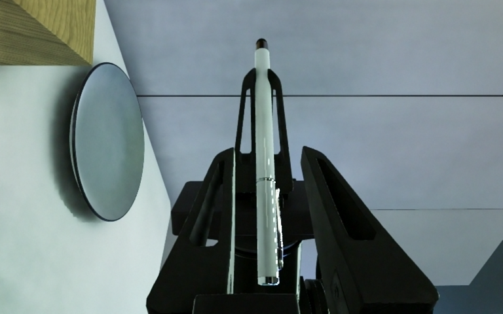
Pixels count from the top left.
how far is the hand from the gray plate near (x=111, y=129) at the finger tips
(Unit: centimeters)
39.4 cm
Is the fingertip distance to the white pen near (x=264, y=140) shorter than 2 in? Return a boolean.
true
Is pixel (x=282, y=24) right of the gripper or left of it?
right
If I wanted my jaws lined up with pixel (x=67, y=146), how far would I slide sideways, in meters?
0.219 m left
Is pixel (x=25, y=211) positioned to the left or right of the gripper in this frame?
left
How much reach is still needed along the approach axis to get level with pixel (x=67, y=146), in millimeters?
193 mm
